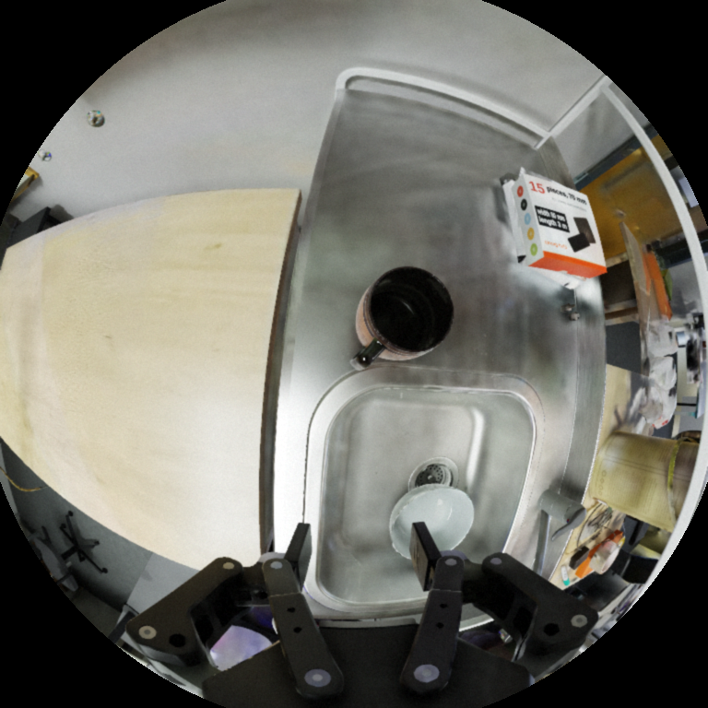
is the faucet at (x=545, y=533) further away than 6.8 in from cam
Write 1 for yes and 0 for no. 1
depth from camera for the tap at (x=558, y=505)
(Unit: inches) 11.7 in
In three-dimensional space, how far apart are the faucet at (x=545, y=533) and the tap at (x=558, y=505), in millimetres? 59 mm
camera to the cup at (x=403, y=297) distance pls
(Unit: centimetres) 33.1 cm
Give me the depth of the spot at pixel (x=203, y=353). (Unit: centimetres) 31.0 cm
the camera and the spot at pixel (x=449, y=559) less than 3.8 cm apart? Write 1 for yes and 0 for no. 0
